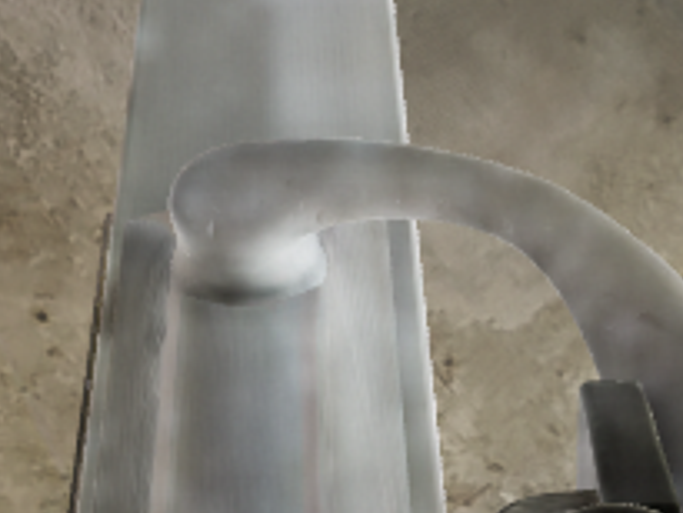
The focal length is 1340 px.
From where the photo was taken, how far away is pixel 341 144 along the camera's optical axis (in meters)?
0.216

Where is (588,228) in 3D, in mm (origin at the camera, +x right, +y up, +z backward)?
(35, 4, -192)

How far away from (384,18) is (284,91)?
0.034m

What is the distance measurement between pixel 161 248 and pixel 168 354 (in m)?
0.027

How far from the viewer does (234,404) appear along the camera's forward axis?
0.211 metres

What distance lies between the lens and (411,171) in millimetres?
208

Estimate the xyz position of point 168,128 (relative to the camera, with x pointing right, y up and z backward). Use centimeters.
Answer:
(-3.4, 2.6, -27.9)

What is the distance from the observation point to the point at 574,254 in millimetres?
189

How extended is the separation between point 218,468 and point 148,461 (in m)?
0.012

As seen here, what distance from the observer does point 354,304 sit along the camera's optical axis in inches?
9.21

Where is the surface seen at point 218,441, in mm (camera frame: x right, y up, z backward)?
(-18, -28, -206)

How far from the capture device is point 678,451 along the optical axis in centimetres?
16.1

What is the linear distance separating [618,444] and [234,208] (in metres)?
0.090

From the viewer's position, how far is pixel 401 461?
219 millimetres

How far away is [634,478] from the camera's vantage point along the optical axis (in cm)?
13.5

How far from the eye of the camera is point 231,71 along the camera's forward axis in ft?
0.958
